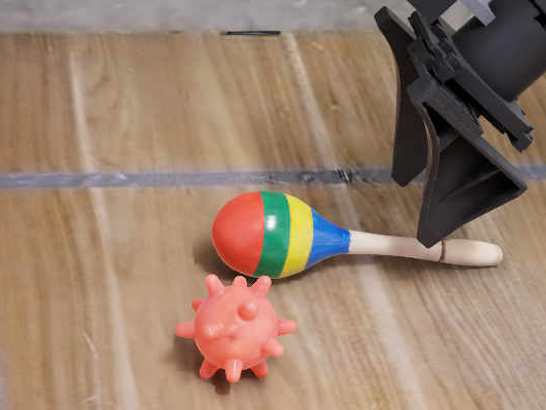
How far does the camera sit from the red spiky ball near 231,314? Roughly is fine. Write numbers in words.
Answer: one hundred thirty-one centimetres
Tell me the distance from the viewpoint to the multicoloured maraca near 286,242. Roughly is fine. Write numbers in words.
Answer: one hundred forty-one centimetres
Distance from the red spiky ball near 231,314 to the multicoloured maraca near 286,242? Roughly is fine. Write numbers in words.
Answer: eleven centimetres
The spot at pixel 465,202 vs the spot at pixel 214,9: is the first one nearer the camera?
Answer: yes
